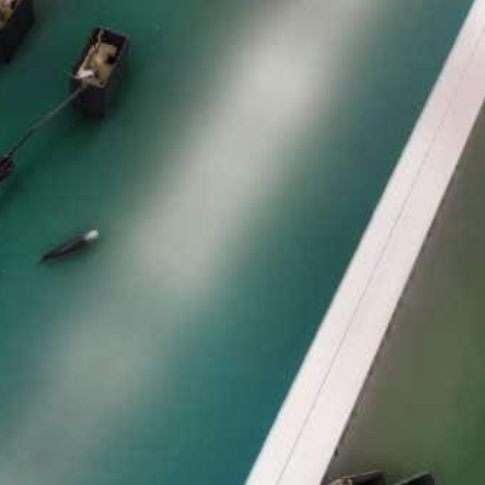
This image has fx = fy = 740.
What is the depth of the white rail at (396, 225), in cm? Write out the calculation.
Real size ≈ 3.9 cm
Endpoints: (372, 214), (425, 239)
Size in the image = √((425 − 372)² + (239 − 214)²) = 59 px
Depth = focal length × real size ÷ size in the image = 740 × 3.9 ÷ 59 = 48.9 cm
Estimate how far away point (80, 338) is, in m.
0.466
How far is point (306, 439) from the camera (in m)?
0.437
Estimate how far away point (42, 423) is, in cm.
44.0
